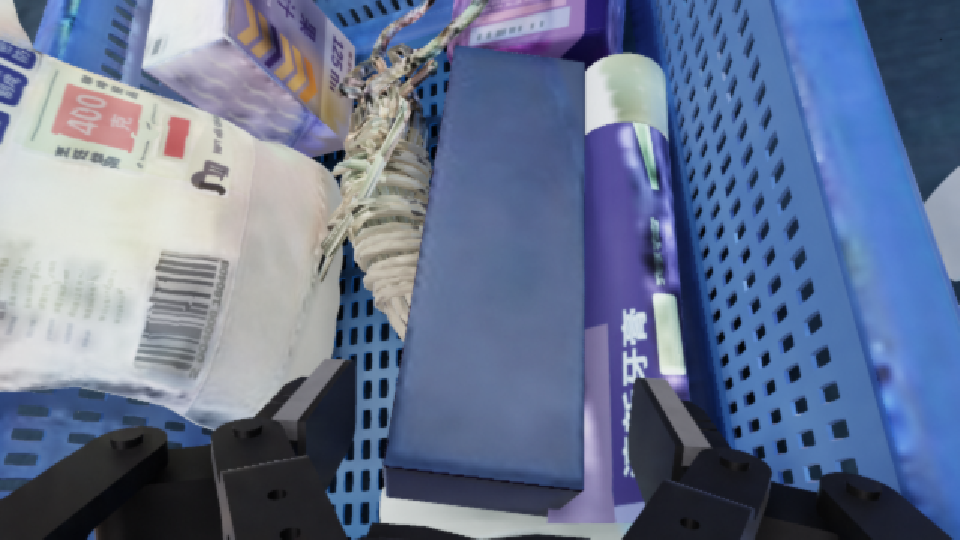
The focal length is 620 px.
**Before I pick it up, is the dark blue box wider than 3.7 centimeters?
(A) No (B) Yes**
B

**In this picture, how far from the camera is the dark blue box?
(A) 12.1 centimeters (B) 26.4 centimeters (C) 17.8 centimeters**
C

